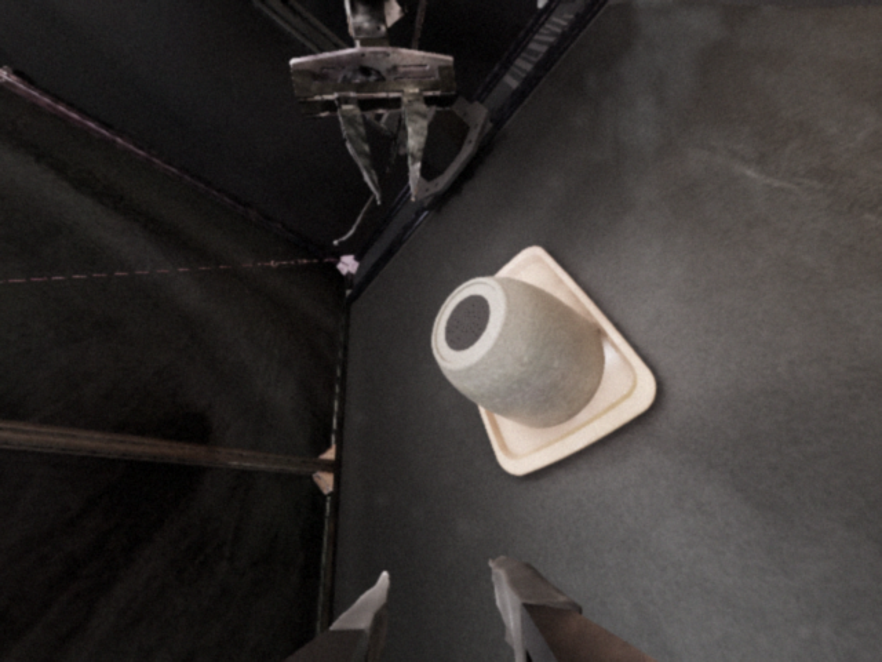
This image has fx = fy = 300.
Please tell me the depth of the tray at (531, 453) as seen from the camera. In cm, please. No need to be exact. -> 26 cm.
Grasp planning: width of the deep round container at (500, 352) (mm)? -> 144 mm.
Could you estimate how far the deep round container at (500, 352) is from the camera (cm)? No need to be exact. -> 20 cm.
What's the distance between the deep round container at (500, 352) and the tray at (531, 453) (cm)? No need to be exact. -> 12 cm.
